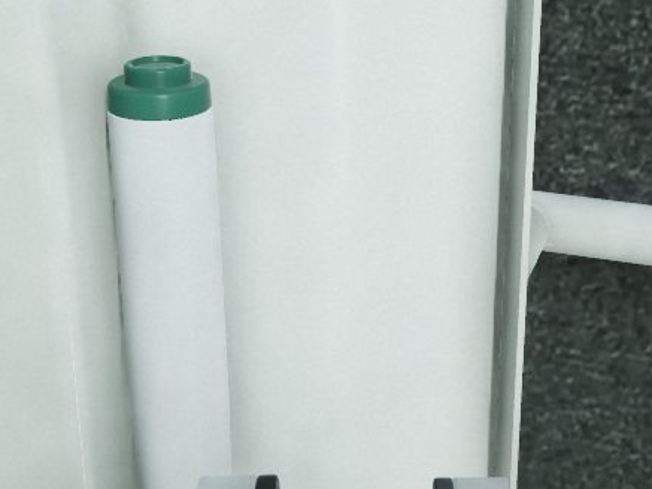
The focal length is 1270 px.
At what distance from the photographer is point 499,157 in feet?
0.695

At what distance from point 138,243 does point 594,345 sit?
756 millimetres

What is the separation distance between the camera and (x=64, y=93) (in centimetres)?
20.9

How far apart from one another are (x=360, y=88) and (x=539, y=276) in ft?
2.405

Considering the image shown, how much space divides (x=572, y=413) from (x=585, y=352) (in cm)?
5.3

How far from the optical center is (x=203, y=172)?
219 mm

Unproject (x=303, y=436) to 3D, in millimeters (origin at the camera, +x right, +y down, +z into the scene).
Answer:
(-4, 37, 245)

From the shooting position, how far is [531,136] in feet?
0.650

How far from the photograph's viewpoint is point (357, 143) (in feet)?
0.722

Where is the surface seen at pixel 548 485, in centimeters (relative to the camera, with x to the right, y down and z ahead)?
(17.5, 19.0, 99.0)

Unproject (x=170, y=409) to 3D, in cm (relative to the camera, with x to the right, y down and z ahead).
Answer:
(-2.8, 3.0, 23.1)

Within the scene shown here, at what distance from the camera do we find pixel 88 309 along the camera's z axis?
22.5cm

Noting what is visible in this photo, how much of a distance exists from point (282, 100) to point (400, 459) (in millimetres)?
72

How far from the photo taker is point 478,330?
0.736ft

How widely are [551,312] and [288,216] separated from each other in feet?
2.402

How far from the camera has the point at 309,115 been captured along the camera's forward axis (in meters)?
0.221

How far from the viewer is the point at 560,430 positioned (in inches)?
38.20
